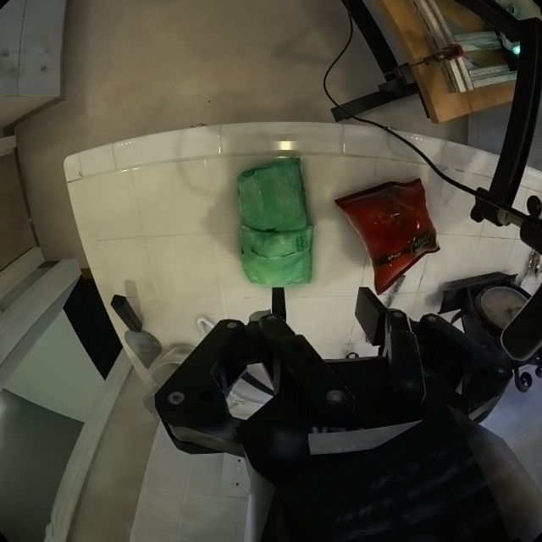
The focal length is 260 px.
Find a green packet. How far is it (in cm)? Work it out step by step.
Pixel: (288, 234)
Edges: (243, 224), (308, 220)
Size in pixels = √((308 − 243)² + (224 − 220)²) = 65 px
Physical size ≈ 8.4 cm
Depth = focal length × physical size / size in pixels = 260 × 8.4 / 65 = 33.6 cm
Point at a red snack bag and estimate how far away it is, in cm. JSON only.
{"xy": [397, 233], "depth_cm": 27.4}
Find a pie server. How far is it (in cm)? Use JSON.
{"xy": [149, 351], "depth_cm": 47.7}
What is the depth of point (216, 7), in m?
0.74
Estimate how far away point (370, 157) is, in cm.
29.9
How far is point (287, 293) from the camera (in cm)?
40.4
